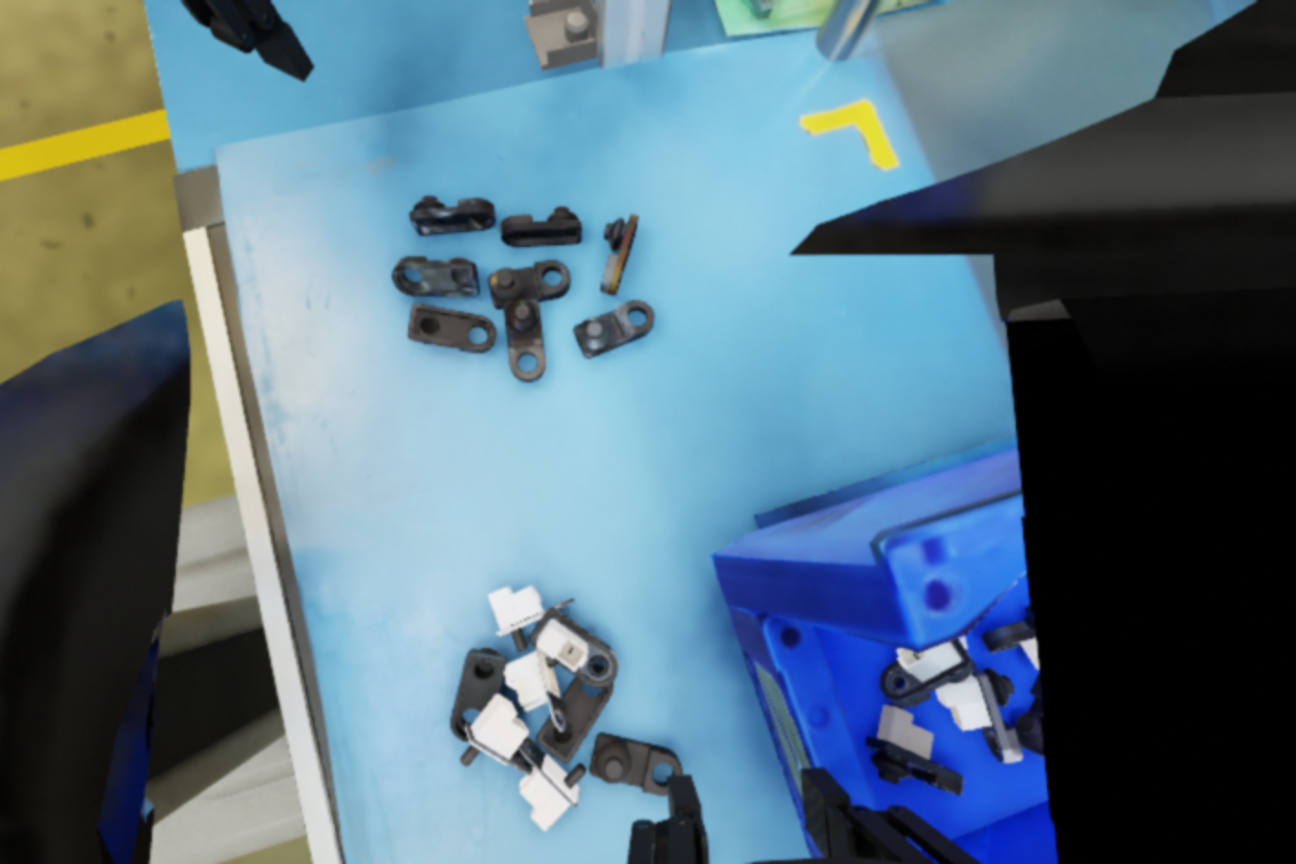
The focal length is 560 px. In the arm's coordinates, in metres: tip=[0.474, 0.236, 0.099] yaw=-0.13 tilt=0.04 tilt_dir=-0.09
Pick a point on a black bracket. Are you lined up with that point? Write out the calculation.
Black bracket: at (628, 767)
Going straight down, the gripper lands at: (683, 693)
Error right in the picture ≈ -0.032 m
Error up in the picture ≈ -0.029 m
Picture right, in the arm's axes = (cos(yaw), sin(yaw)) = (cos(-0.13), sin(-0.13)) = (0.992, -0.130)
Picture up, in the arm's axes = (-sin(yaw), cos(yaw)) = (0.130, 0.992)
Move = error right · picture right + error up · picture up = -0.032 · (0.992, -0.130) + (-0.029) · (0.130, 0.992) = (-0.036, -0.025) m
Target = tip + move = (0.474, 0.236) + (-0.036, -0.025) = (0.438, 0.211) m
Length of the move = √((-0.036)² + (-0.025)²) = 0.044 m
Lined up (within 0.02 m)? 0.044 ≥ 0.02, so no
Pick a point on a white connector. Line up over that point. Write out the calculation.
White connector: at (546, 799)
Going straight down, the gripper lands at: (683, 693)
Error right in the picture ≈ -0.073 m
Error up in the picture ≈ -0.040 m
Picture right, in the arm's axes = (cos(yaw), sin(yaw)) = (cos(-0.13), sin(-0.13)) = (0.992, -0.130)
Picture up, in the arm's axes = (-sin(yaw), cos(yaw)) = (0.130, 0.992)
Move = error right · picture right + error up · picture up = -0.073 · (0.992, -0.130) + (-0.040) · (0.130, 0.992) = (-0.078, -0.030) m
Target = tip + move = (0.474, 0.236) + (-0.078, -0.030) = (0.396, 0.206) m
Length of the move = √((-0.078)² + (-0.030)²) = 0.084 m
Lined up to begin with (within 0.02 m)? 0.084 ≥ 0.02, so no
